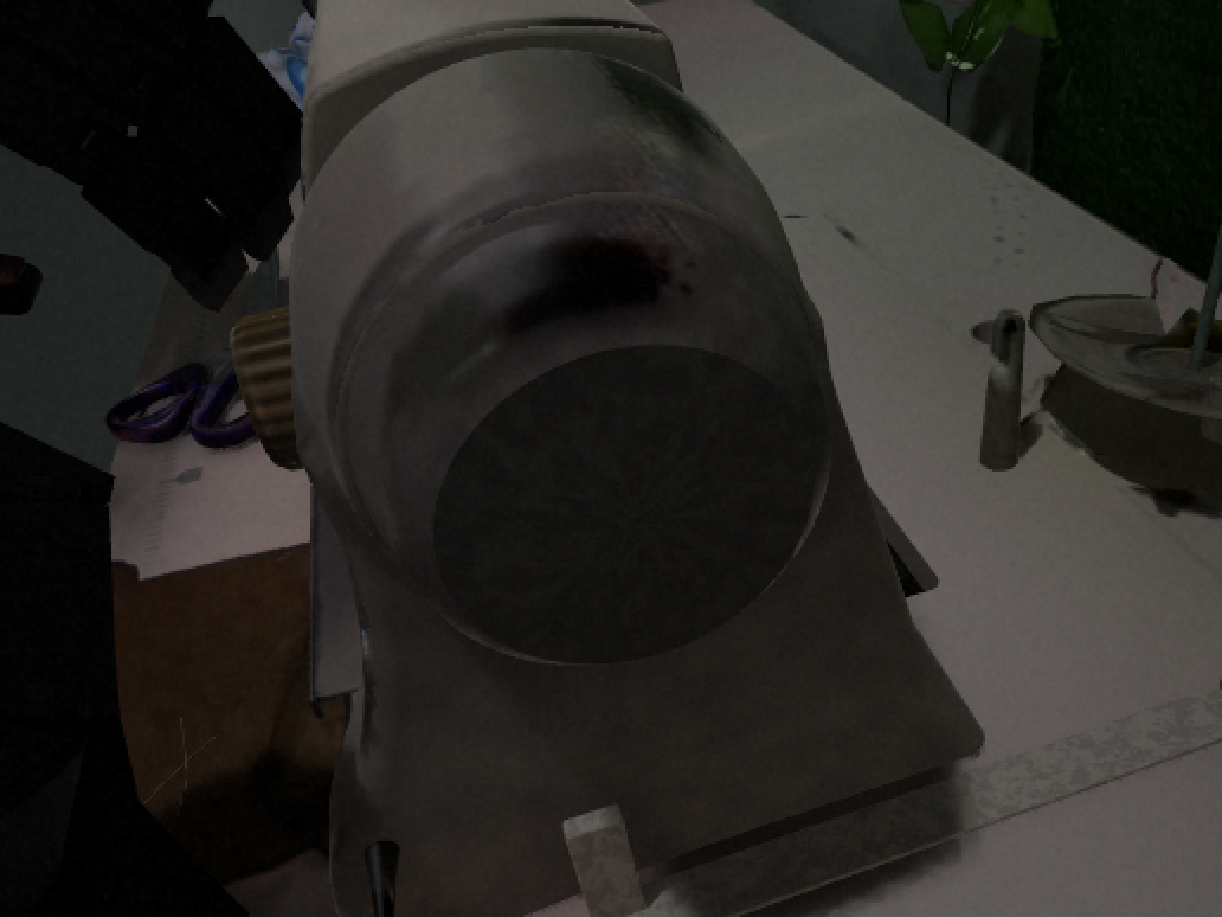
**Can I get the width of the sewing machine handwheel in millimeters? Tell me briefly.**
The real width of the sewing machine handwheel is roughly 75 millimetres.

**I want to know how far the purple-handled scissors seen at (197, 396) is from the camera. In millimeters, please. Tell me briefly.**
The purple-handled scissors seen at (197, 396) appears at a camera distance of 517 millimetres.

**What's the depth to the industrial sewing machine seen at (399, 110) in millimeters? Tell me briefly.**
The depth of the industrial sewing machine seen at (399, 110) is 193 millimetres.

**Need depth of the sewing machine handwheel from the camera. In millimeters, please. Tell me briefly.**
The camera sees the sewing machine handwheel at a depth of 153 millimetres.

